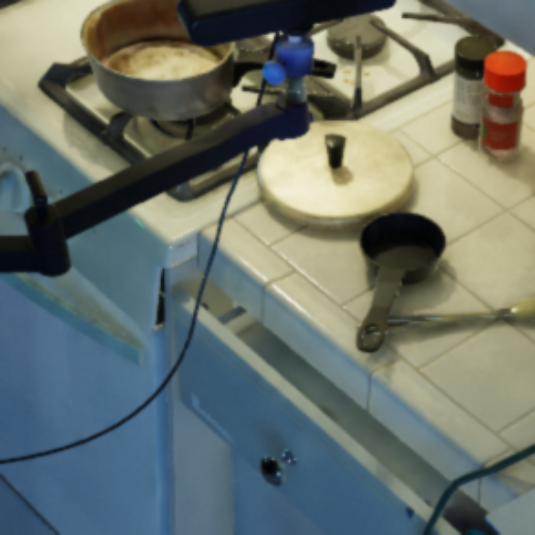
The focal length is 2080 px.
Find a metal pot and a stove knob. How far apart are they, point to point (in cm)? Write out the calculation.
Metal pot: at (152, 37), depth ≈ 227.1 cm
Stove knob: at (8, 181), depth ≈ 220.8 cm
Offset across the image ≈ 21.3 cm
Depth offset = 227.1 - 220.8 = 6.3 cm
Distance = sqrt(offset across the image^2 + depth offset^2) = sqrt(21.3^2 + 6.3^2) = 22.2 cm
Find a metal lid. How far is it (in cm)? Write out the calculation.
Position in the image: (353, 185)
Edge pixels: (255, 175), (414, 175)
Size in pixels = 414 - 255 = 159 px
True size ≈ 16.2 cm
Distance from the camera = focal length * true size / size in pixels = 2080 * 16.2 / 159 = 211.9 cm
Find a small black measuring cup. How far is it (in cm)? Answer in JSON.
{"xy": [404, 262], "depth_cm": 205.7}
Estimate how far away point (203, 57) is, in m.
2.26
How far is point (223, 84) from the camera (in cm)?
218.1
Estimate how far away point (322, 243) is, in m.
2.08
